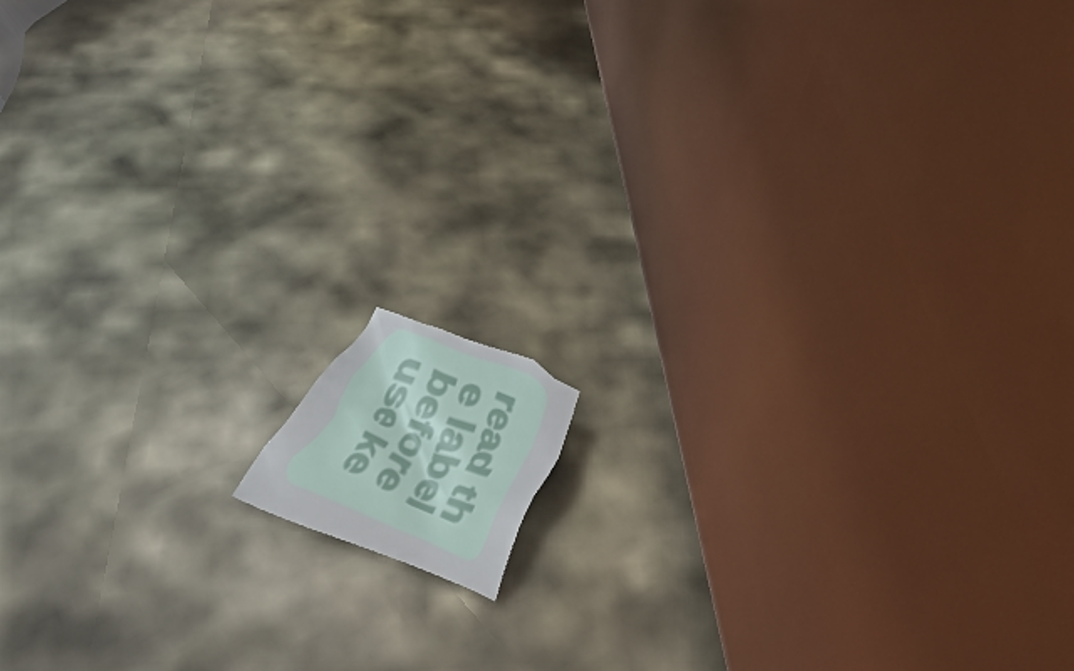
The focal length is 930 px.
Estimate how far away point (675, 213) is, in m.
0.151
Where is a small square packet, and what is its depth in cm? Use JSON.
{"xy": [430, 426], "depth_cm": 15.2}
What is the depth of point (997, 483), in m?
0.068
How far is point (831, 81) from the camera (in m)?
0.093
